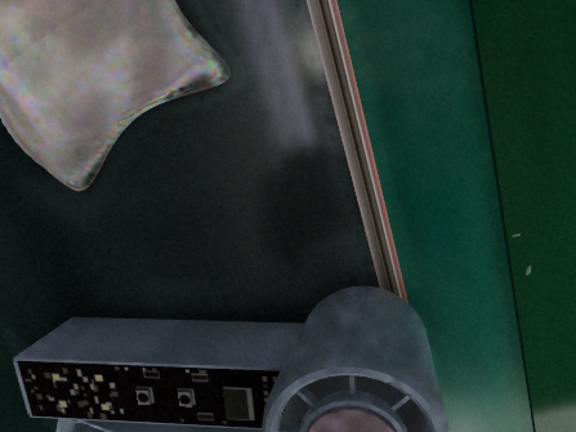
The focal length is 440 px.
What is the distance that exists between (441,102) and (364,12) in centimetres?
4.1

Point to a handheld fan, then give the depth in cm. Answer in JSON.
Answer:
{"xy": [343, 370], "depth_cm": 12.1}

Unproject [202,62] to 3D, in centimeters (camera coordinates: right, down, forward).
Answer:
(-2.8, -5.3, 15.8)

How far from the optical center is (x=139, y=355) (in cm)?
16.4

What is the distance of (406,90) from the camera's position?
155 mm

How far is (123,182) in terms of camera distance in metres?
0.18

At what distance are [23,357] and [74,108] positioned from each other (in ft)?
0.30

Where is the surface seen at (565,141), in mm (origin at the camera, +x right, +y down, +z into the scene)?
(105, -28, 153)

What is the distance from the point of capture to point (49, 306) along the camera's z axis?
20.0cm

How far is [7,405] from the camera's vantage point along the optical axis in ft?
0.72

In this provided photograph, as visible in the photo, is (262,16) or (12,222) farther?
(12,222)

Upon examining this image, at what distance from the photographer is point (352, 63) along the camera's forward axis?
0.15 meters

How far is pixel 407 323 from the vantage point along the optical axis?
152 mm

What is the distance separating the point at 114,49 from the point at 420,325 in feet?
0.47

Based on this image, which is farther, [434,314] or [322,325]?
[434,314]

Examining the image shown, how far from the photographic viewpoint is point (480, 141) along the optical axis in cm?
15.6

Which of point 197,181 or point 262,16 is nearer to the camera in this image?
point 262,16

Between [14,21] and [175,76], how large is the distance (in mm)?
49
